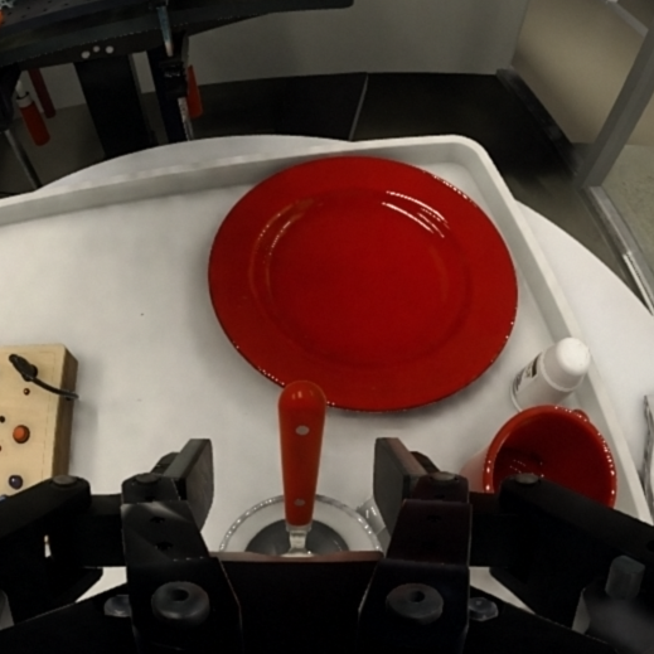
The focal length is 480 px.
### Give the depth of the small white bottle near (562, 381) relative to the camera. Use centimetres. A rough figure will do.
That's 30cm.

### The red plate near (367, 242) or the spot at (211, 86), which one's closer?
The red plate near (367, 242) is nearer the lens.

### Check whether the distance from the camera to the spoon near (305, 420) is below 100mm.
No

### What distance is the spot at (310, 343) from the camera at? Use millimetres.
Roughly 363mm from the viewpoint.

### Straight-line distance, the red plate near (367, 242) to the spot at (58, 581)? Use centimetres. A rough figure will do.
I get 37cm.

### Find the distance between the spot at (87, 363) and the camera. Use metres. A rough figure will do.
Roughly 0.34m from the viewpoint.

